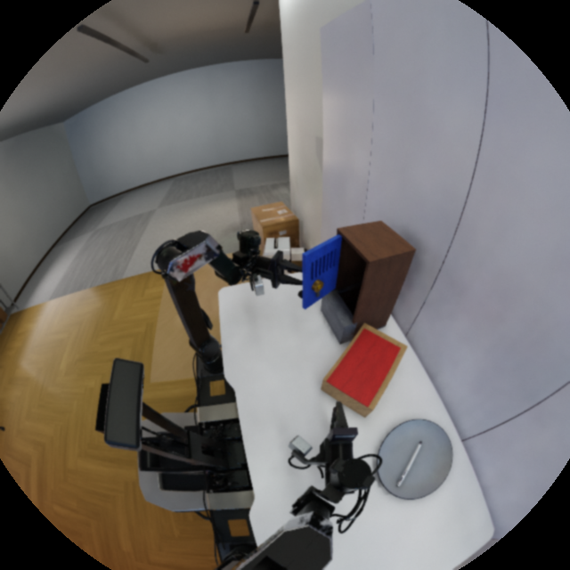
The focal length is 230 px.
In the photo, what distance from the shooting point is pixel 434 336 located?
543 mm

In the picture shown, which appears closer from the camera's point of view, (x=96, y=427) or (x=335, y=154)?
(x=96, y=427)

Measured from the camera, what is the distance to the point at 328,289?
2.219 feet

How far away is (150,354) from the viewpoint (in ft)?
4.947

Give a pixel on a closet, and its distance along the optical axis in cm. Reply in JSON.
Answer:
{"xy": [357, 261], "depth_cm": 67.6}

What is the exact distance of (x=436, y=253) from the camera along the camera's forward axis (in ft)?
1.599

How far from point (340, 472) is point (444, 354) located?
43.1 centimetres

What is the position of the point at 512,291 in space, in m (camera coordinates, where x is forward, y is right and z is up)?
(0.281, 0.428, -0.013)

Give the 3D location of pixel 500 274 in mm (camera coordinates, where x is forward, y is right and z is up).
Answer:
(308, 418, 20)

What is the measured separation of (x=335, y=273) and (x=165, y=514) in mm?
1562

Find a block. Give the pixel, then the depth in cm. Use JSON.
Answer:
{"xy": [354, 407], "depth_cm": 51.8}

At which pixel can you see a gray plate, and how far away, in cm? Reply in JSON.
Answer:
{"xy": [419, 483], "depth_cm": 35.0}

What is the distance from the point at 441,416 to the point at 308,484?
0.410 m

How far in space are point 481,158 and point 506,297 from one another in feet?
0.892

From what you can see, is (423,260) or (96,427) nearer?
(96,427)

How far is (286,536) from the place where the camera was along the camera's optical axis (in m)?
0.149

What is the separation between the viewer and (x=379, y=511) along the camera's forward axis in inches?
12.67

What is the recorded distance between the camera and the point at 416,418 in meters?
0.489

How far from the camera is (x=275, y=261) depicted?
61.4 cm

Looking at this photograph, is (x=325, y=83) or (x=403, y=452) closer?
(x=403, y=452)

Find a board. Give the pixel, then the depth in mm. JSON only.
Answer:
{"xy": [373, 356], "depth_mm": 561}
